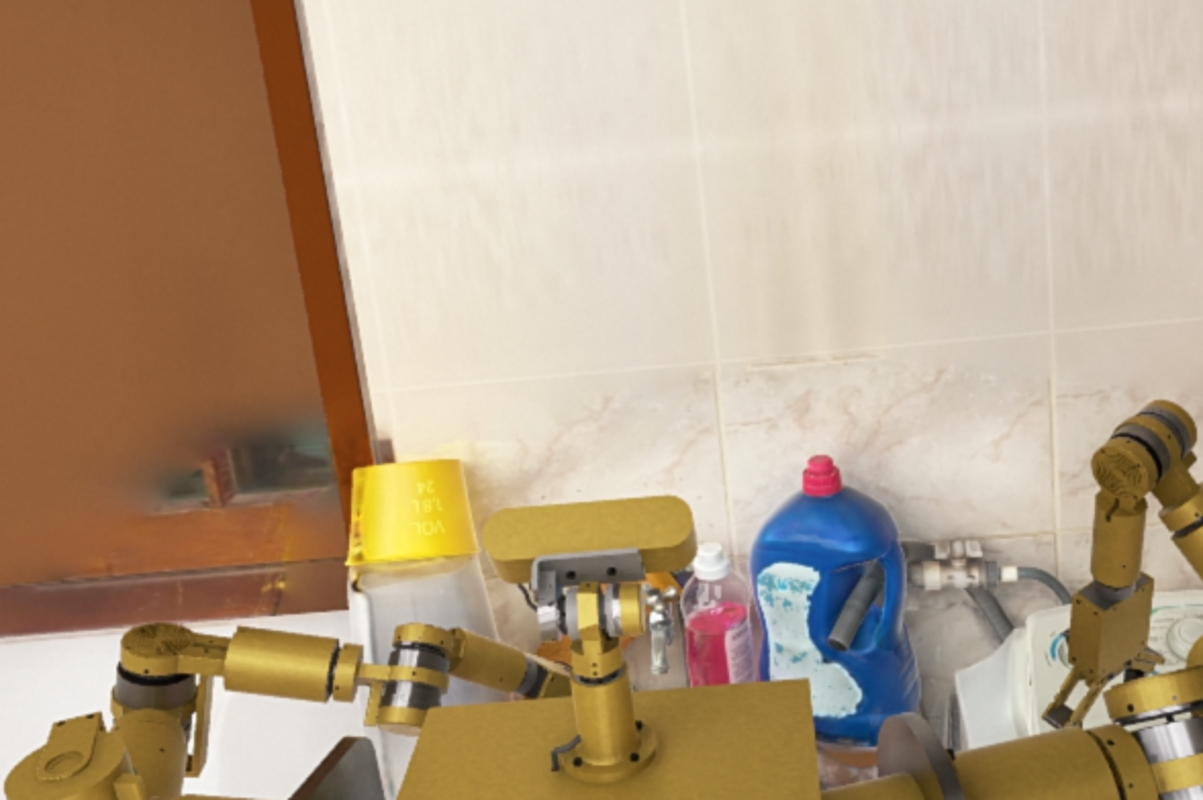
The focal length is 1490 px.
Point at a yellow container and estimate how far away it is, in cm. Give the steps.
Position in the image: (401, 511)
Edge pixels: (351, 517), (469, 504)
Size in pixels = sqrt((469 - 351)^2 + (517 - 504)^2) = 119 px
Physical size ≈ 14.0 cm
Distance = focal length * physical size / size in pixels = 1490 * 14.0 / 119 = 175.3 cm
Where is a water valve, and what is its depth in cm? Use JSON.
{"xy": [954, 578], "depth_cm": 186.7}
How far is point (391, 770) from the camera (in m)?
1.786
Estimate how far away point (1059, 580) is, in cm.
190.0
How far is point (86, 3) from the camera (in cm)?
174.2
